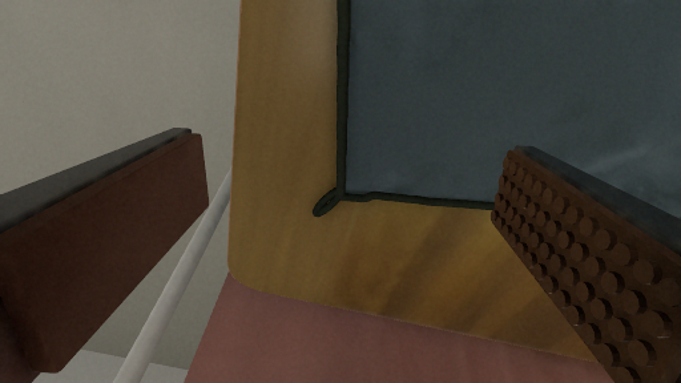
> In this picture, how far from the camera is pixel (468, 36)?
Around 0.202 m.
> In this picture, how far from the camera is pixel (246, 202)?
Around 0.315 m.
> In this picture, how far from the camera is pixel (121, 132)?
Around 1.193 m.
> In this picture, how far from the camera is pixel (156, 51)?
Around 0.996 m.
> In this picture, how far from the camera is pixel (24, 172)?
Around 1.362 m.
